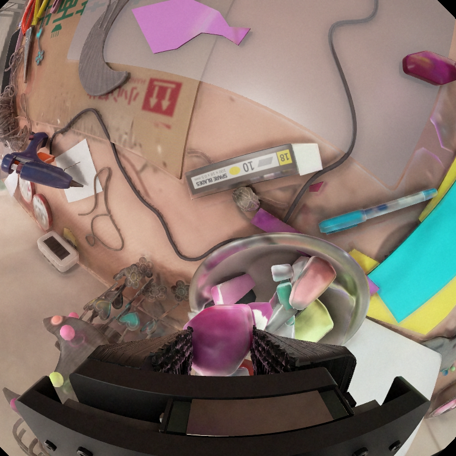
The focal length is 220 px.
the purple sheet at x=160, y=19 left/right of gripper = left
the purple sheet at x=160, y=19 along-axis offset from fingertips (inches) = 1
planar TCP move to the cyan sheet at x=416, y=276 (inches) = 8 right / 1 up
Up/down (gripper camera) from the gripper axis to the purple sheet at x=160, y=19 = up
